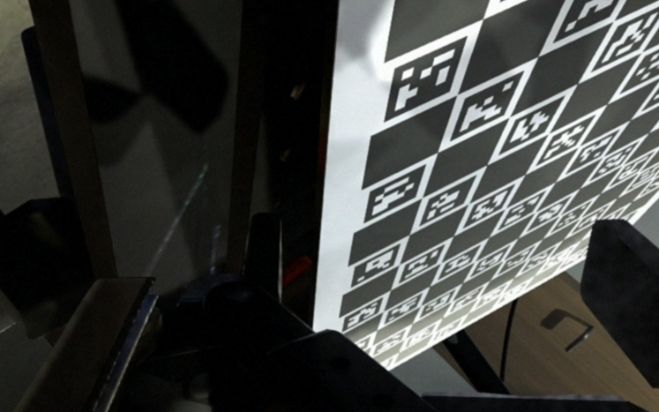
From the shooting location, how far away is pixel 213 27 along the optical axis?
5.47 inches

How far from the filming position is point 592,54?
0.494 feet

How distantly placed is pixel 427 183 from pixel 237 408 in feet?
0.236

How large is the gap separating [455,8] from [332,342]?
56 mm

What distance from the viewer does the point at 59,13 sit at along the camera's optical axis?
0.369ft

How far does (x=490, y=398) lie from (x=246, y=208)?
0.112m

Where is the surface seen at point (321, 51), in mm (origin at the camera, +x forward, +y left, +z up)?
(160, 2, 37)

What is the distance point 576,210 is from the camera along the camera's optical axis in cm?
26.5

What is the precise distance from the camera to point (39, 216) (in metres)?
0.224

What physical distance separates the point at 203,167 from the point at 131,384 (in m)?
0.079

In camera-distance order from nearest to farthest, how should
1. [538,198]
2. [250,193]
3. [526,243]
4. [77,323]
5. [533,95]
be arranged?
1. [77,323]
2. [533,95]
3. [250,193]
4. [538,198]
5. [526,243]

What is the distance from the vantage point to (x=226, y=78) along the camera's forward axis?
155mm

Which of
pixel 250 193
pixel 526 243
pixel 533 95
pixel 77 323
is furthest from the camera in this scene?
pixel 526 243

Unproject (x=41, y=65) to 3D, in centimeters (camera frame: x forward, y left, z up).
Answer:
(29.2, 13.0, 6.3)

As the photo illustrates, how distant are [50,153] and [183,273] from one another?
9.6 centimetres

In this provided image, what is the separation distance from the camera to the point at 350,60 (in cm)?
10.3

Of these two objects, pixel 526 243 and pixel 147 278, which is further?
pixel 526 243

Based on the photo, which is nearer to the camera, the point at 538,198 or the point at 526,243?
the point at 538,198

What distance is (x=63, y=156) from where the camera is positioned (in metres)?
0.266

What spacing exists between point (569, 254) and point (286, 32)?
0.786 ft

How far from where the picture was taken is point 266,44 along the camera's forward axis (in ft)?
0.466

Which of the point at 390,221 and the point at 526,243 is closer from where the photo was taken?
the point at 390,221

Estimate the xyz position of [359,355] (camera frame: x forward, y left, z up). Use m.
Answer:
(0.092, -0.004, -0.021)
